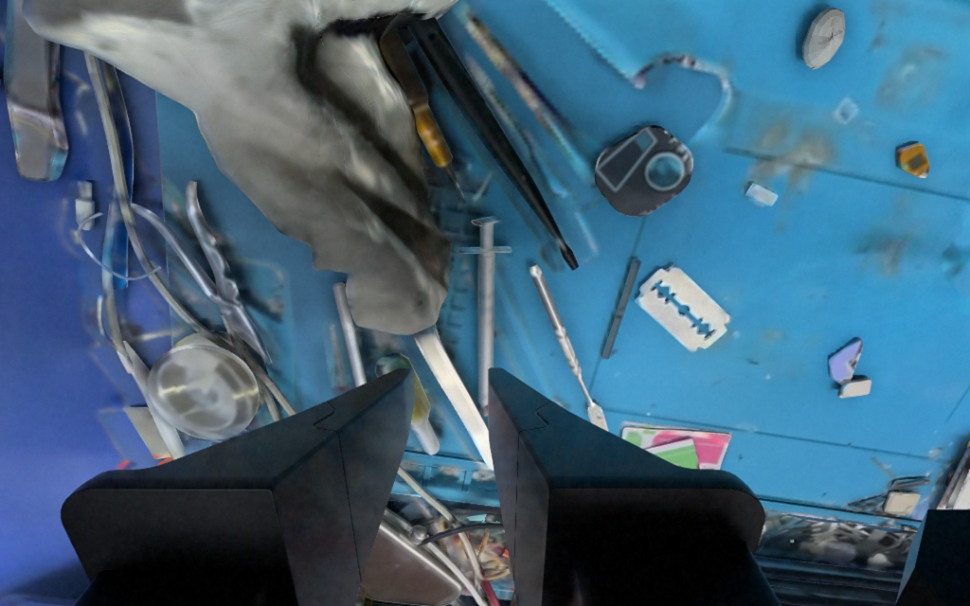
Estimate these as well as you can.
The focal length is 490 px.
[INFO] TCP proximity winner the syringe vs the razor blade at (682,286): the syringe
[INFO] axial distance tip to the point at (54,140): 0.067 metres
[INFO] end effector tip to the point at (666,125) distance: 0.121 metres
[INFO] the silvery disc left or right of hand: left
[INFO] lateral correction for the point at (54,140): left
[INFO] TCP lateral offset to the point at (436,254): left by 0.009 metres
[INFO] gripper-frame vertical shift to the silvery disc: down by 0.047 metres
